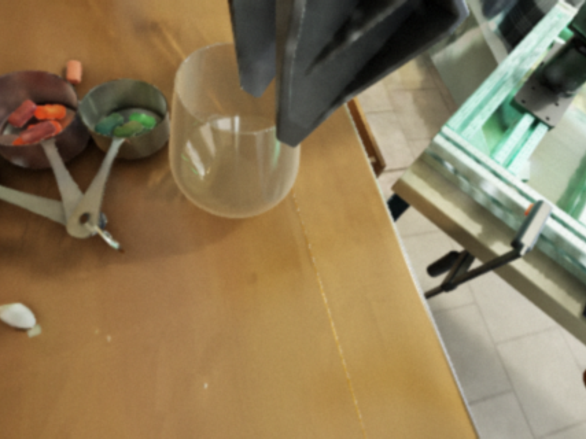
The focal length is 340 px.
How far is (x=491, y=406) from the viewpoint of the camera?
110.3 cm

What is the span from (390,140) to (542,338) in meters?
0.94

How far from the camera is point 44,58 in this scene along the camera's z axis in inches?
12.31

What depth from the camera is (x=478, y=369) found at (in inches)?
45.13

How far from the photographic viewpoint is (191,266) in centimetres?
25.6

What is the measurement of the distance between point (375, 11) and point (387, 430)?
0.24 m

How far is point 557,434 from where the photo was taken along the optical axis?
1102 millimetres

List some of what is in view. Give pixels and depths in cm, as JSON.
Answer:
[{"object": "green jelly sweet", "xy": [114, 118], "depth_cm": 28.4}, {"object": "orange jelly sweet", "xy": [48, 114], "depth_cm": 28.0}]

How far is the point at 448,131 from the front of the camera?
0.45m

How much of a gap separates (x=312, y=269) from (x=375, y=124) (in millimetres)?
1391

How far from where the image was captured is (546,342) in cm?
123.0

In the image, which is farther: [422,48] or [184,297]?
[184,297]

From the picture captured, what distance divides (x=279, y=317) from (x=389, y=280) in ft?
0.31

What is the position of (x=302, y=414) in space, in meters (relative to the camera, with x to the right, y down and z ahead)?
(0.006, 0.129, 0.227)

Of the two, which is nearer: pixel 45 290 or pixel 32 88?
pixel 45 290

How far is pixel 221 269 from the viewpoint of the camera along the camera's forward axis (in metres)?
0.26

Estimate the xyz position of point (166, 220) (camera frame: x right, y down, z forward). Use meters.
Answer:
(-0.098, 0.001, 0.268)

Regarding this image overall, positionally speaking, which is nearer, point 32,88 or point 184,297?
point 184,297
